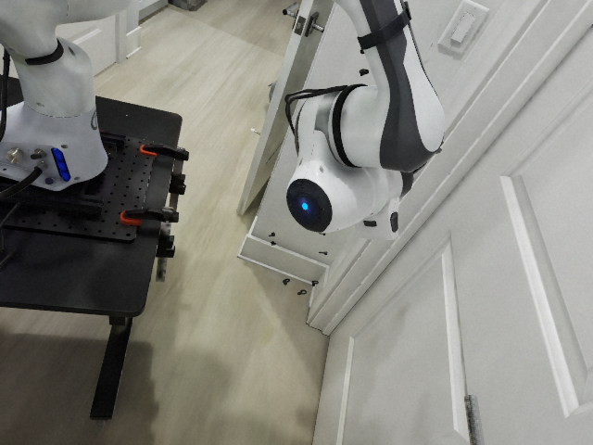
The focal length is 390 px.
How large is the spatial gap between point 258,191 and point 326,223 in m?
1.57

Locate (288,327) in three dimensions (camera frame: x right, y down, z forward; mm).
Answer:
(-32, 428, 1593)

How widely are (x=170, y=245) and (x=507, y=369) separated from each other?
26.38 inches

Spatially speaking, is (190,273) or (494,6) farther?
(190,273)

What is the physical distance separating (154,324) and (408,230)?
0.96 m

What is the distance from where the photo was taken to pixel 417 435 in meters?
0.77

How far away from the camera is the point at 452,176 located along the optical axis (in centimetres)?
99.5

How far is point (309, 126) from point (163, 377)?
115.4 cm

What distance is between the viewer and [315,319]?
158.4cm

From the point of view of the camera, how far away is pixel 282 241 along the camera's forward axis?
1648mm

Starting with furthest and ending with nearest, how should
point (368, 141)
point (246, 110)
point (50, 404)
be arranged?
1. point (246, 110)
2. point (50, 404)
3. point (368, 141)

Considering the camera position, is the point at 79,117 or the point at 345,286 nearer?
the point at 79,117

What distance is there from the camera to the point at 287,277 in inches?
69.15

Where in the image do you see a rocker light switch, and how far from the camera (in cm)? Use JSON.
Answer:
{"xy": [465, 20], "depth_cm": 95.8}

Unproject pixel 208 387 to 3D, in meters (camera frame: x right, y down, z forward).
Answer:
(-0.301, 0.565, 1.346)

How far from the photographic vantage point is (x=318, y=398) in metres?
1.44

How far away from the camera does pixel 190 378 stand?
1.34 metres

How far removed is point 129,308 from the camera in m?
0.68
